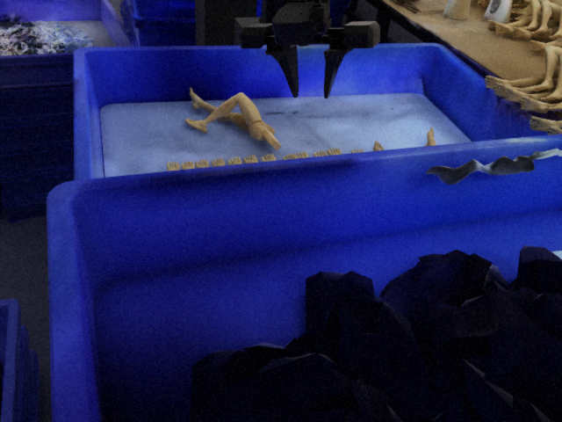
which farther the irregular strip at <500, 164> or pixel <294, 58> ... pixel <294, 58>
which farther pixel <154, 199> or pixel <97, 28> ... pixel <97, 28>
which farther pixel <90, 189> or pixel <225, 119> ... pixel <225, 119>
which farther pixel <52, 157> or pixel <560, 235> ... pixel <52, 157>
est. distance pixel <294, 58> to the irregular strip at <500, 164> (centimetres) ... 35
